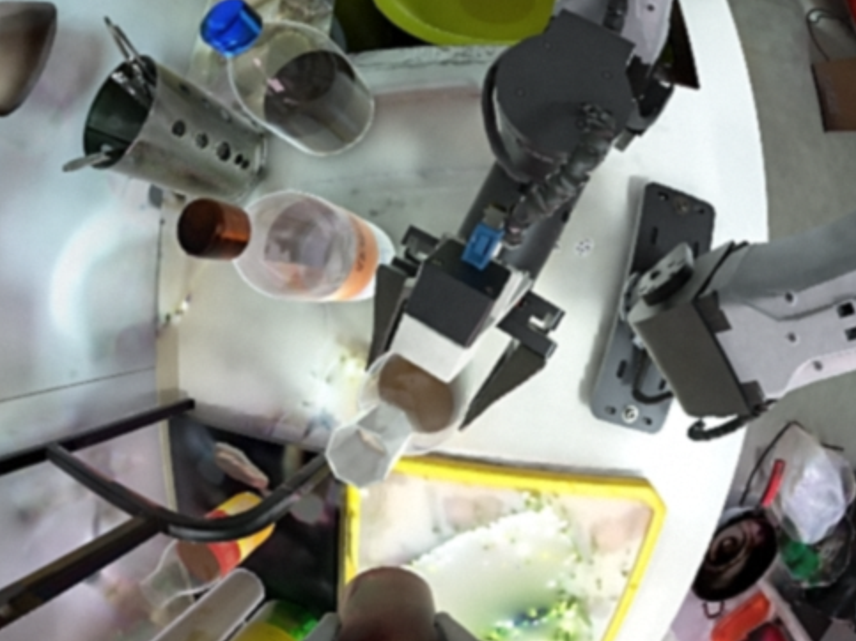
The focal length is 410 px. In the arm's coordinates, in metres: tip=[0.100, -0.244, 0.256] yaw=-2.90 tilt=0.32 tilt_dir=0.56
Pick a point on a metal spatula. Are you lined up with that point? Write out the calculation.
Metal spatula: at (6, 82)
Going straight down, the gripper lands at: (466, 422)
Gap right in the picture ≈ -0.278 m
Gap up in the picture ≈ 0.271 m
Picture right, in the arm's axes = (cos(yaw), sin(yaw)) = (cos(-2.90), sin(-2.90)) = (-0.971, -0.239)
Picture up, in the arm's axes = (-sin(yaw), cos(yaw)) = (0.239, -0.971)
Move = gap right · picture right + gap up · picture up = -0.278 · (-0.971, -0.239) + 0.271 · (0.239, -0.971) = (0.335, -0.197) m
Target = tip + move = (0.100, -0.244) + (0.335, -0.197) = (0.435, -0.441) m
Distance to move = √(0.335² + (-0.197)²) = 0.389 m
Lined up (within 0.02 m)? 0.389 ≥ 0.02, so no
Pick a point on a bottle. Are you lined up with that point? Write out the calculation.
Bottle: at (326, 259)
Going straight down, the gripper lands at: (466, 422)
Gap right in the picture ≈ -0.068 m
Gap up in the picture ≈ 0.129 m
Picture right, in the arm's axes = (cos(yaw), sin(yaw)) = (cos(-2.90), sin(-2.90)) = (-0.971, -0.239)
Picture up, in the arm's axes = (-sin(yaw), cos(yaw)) = (0.239, -0.971)
Move = gap right · picture right + gap up · picture up = -0.068 · (-0.971, -0.239) + 0.129 · (0.239, -0.971) = (0.097, -0.109) m
Target = tip + move = (0.100, -0.244) + (0.097, -0.109) = (0.197, -0.353) m
Distance to move = √(0.097² + (-0.109)²) = 0.146 m
Lined up (within 0.02 m)? 0.146 ≥ 0.02, so no
